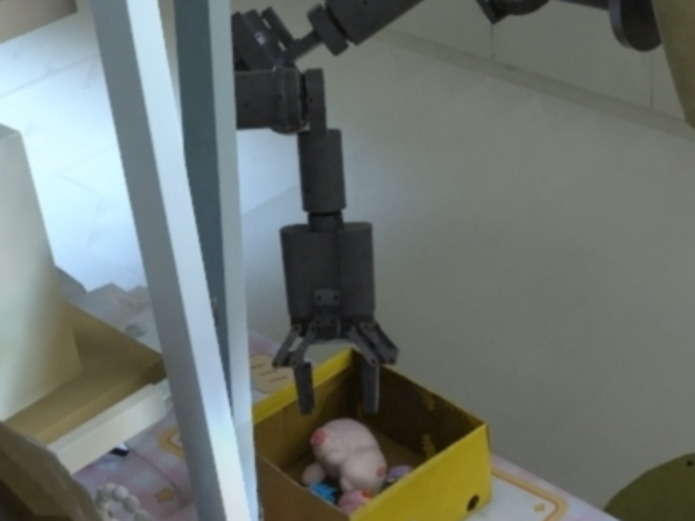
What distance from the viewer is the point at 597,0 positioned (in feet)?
5.540

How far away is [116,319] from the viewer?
82.69 inches

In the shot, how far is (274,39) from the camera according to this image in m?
1.775

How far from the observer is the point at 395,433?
1825mm

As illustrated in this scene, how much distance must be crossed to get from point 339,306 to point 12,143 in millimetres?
699

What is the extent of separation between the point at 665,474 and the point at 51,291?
1542mm

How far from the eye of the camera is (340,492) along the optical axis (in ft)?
5.785

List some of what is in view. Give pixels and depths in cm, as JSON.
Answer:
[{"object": "pink plush pig", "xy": [344, 459], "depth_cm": 172.9}]

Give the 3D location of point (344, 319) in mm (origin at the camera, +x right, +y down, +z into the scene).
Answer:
(-4, 64, 1564)

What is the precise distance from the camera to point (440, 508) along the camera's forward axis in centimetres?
166.4

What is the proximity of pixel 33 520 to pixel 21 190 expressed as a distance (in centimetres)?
30.4

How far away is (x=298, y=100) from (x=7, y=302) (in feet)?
2.073

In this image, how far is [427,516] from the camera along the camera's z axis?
165.3cm

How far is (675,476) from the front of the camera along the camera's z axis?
227.1cm

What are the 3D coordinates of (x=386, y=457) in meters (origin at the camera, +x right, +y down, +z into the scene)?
(0.048, 0.245, 1.811)
